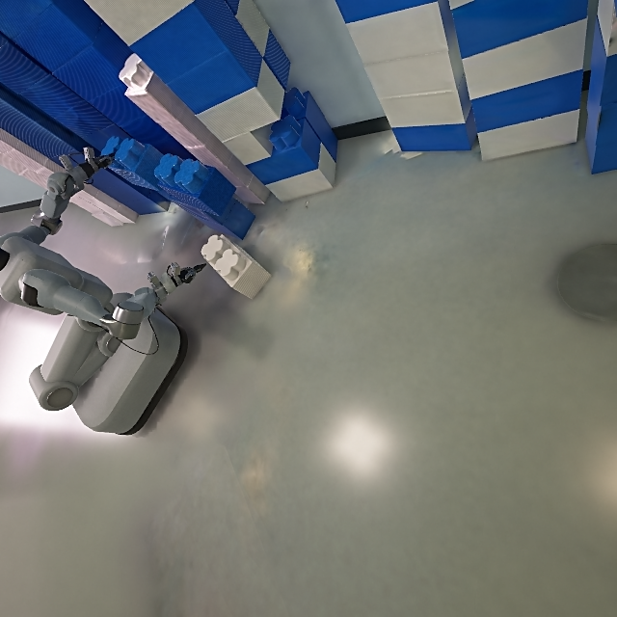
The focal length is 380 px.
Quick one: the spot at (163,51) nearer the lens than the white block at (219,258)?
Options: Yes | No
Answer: Yes
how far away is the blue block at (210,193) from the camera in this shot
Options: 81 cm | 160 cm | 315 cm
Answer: 160 cm
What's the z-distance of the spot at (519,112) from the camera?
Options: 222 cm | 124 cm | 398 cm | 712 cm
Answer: 124 cm
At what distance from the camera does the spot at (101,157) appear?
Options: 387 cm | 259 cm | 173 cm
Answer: 173 cm
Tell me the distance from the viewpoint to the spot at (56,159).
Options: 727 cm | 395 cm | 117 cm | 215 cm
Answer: 215 cm
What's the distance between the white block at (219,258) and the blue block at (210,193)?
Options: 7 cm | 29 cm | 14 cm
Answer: 29 cm
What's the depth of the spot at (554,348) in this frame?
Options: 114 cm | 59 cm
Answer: 114 cm
